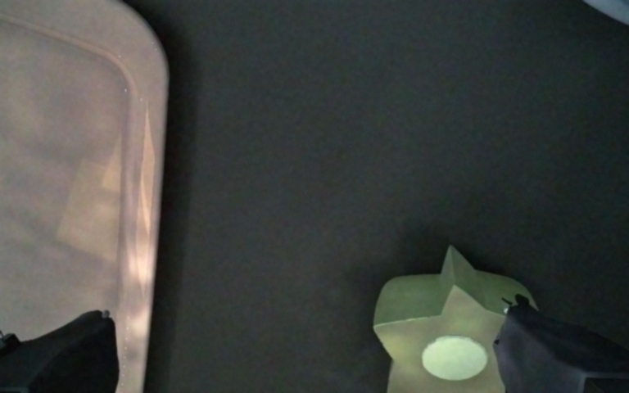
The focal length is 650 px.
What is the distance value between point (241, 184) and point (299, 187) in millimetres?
17

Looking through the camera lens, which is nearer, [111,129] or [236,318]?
[111,129]

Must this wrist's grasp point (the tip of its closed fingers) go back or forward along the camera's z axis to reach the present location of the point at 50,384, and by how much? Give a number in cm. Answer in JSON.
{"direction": "back", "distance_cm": 1.7}

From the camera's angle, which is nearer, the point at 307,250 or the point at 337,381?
the point at 307,250

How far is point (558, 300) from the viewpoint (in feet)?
0.69

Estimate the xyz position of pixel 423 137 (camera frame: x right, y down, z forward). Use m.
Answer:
(0.031, -0.017, 0.185)

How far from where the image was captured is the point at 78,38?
15.8 cm

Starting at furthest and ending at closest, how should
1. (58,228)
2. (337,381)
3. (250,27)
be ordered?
(337,381) → (58,228) → (250,27)

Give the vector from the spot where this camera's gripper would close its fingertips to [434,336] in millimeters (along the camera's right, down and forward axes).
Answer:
(35, 14, 77)

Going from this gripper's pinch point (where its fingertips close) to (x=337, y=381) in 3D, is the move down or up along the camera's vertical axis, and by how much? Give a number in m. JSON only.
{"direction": "down", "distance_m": 0.040}

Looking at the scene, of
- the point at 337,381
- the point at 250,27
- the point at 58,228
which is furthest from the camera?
the point at 337,381

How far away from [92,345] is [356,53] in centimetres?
10.6

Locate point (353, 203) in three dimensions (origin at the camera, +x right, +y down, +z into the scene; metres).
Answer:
(0.012, 0.002, 0.195)

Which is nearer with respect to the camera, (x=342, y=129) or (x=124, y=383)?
(x=342, y=129)

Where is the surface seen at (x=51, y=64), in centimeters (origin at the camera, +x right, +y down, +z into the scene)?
(-7.0, -3.5, 17.2)

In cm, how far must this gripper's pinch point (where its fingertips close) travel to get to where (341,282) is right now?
10.5

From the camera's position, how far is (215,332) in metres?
0.22

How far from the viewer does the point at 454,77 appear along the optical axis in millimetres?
176

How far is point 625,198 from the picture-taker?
193mm

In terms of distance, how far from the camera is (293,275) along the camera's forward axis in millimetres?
208

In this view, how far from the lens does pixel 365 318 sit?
0.708 ft

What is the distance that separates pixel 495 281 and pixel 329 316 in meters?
0.06

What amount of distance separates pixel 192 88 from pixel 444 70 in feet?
0.23

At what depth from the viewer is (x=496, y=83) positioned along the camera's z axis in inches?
6.96

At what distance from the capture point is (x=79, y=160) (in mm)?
186

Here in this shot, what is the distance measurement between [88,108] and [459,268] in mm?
111

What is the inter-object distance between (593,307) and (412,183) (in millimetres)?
77
